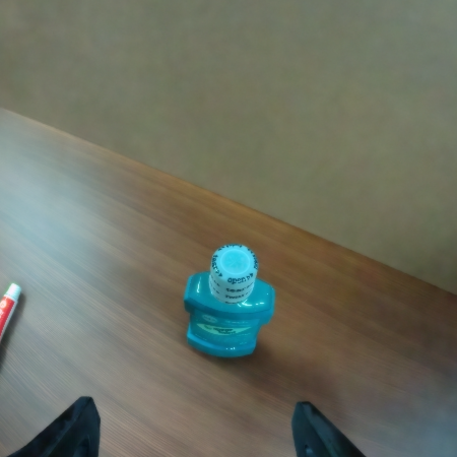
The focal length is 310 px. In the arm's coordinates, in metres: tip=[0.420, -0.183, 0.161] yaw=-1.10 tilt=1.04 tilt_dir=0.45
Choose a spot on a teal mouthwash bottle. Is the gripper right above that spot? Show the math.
Teal mouthwash bottle: at (223, 330)
Going straight down, the gripper lands at: (197, 432)
Offset right in the image ≈ 0.022 m
Offset up in the image ≈ 0.090 m
Image right, in the arm's axes = (cos(yaw), sin(yaw)) = (cos(-1.10), sin(-1.10)) = (0.454, -0.891)
Image up, in the arm's axes = (-sin(yaw), cos(yaw)) = (0.891, 0.454)
Move = offset right * image right + offset up * image up = 0.022 * (0.454, -0.891) + 0.090 * (0.891, 0.454) = (0.090, 0.021) m
Goal = tip + move = (0.420, -0.183) + (0.090, 0.021) = (0.510, -0.162) m
Length of the move = sqrt(0.090^2 + 0.021^2) = 0.092 m
Lined up (within 0.02 m)? 0.092 >= 0.02, so no
